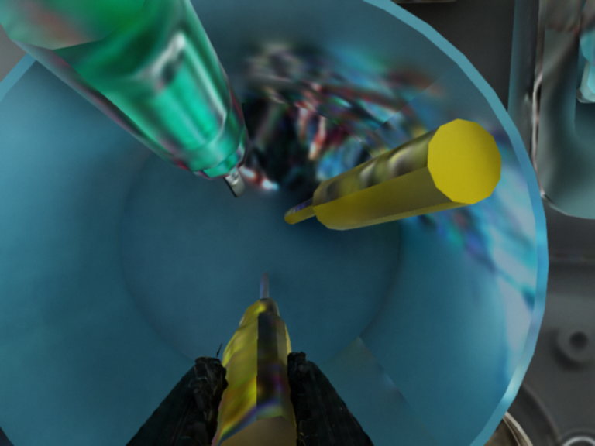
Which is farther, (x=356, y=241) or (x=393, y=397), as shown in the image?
(x=356, y=241)

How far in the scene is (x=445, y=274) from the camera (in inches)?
6.11

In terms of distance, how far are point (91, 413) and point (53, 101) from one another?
0.070 m

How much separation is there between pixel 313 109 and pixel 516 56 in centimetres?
8.9

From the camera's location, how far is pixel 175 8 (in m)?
0.081

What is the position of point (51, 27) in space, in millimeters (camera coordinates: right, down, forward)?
(-31, -25, 71)

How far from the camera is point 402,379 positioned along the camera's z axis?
0.493ft

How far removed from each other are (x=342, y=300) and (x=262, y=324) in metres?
0.100

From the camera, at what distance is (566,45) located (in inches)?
6.80

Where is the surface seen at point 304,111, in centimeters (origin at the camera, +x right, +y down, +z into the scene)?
(0.2, -4.2, 21.2)

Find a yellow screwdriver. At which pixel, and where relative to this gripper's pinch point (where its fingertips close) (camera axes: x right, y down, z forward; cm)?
(454, 164), offset (3.6, -3.9, 0.5)

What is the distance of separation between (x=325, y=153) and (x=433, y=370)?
100 millimetres

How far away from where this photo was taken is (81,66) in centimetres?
7.6

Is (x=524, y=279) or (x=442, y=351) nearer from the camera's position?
(x=524, y=279)

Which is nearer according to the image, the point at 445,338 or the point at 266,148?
the point at 445,338

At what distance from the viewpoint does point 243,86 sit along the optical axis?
0.184 m

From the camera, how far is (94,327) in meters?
0.161

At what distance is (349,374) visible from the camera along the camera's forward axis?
0.184 m
